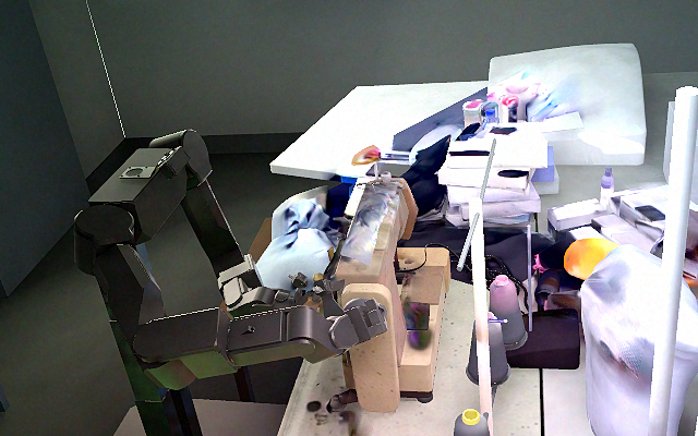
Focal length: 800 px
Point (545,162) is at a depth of 2.3 metres.
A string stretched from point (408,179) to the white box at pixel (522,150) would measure 0.4 metres.
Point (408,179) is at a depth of 2.6 metres.
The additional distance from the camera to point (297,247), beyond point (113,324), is 0.7 metres.
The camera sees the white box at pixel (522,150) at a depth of 2.3 metres.
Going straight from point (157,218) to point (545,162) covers 1.1 metres.
